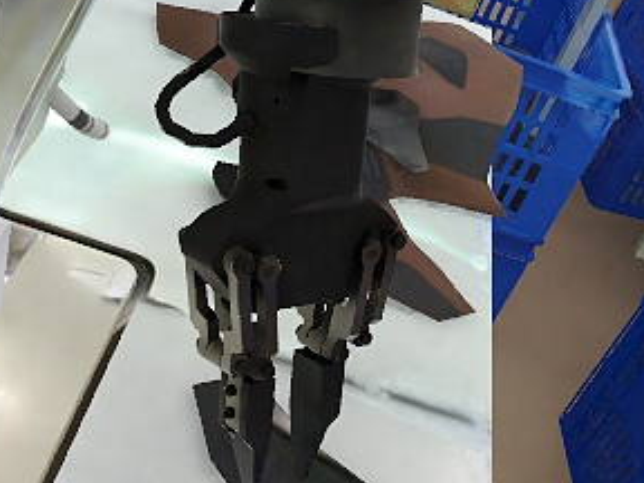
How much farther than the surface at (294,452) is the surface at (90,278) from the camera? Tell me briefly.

The surface at (90,278) is farther from the camera than the surface at (294,452) by 10.5cm.

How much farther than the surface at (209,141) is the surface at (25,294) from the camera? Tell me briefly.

The surface at (25,294) is farther from the camera than the surface at (209,141) by 16.8cm.

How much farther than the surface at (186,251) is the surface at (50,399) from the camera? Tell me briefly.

The surface at (50,399) is farther from the camera than the surface at (186,251) by 9.6cm.

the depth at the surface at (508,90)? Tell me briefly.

In this image, the depth of the surface at (508,90) is roughly 86.7cm.

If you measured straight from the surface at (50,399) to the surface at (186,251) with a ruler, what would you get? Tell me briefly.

Taking depth into account, the surface at (50,399) and the surface at (186,251) are 14.5cm apart.

